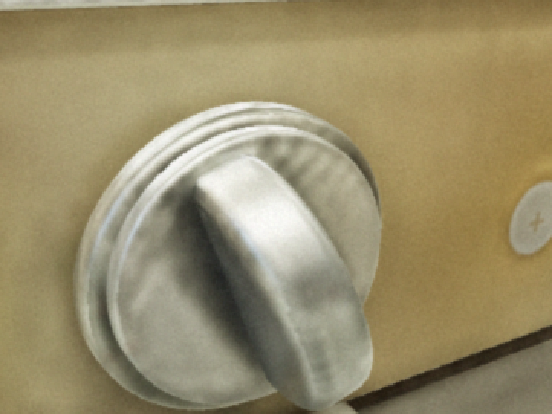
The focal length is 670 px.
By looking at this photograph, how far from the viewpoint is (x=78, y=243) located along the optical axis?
0.338ft

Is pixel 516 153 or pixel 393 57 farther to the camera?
pixel 516 153

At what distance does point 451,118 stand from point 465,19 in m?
0.019

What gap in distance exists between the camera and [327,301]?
0.087m

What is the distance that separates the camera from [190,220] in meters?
0.096

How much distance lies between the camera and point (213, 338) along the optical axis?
10.6cm

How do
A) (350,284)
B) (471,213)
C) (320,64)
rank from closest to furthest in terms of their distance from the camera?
1. (350,284)
2. (320,64)
3. (471,213)

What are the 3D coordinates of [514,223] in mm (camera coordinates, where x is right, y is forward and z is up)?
(56, 158, -4)

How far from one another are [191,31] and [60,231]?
0.119 ft

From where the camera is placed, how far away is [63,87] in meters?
0.095

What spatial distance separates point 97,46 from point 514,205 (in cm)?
10.3

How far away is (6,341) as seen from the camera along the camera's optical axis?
10.2 cm

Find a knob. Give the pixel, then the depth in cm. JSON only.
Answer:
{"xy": [276, 257], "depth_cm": 8.6}

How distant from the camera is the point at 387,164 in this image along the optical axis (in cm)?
13.2

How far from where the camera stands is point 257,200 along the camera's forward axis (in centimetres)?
8.9

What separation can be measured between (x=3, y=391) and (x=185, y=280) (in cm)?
3.5

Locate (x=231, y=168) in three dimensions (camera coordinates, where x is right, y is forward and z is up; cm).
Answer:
(-0.6, 9.4, 0.5)

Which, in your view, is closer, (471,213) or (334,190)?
(334,190)
